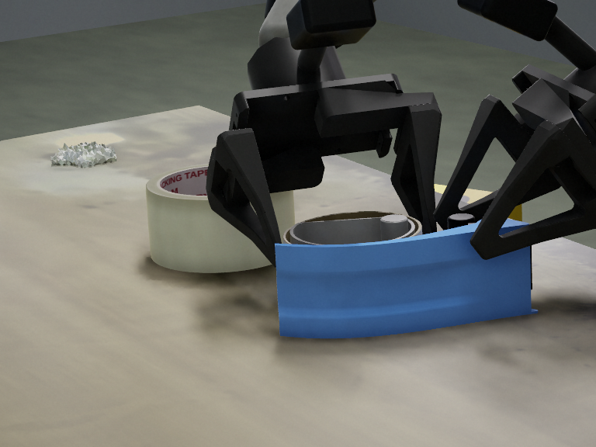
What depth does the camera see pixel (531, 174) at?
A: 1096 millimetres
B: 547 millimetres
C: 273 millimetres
A
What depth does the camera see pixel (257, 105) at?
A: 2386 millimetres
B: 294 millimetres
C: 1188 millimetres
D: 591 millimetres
C
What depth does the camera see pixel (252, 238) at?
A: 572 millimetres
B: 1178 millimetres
B
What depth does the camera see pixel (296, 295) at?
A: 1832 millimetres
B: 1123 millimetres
B
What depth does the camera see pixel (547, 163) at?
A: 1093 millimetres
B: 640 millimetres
A
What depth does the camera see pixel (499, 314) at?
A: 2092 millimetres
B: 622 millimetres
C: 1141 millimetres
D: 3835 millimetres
C
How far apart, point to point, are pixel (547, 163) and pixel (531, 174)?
11 millimetres
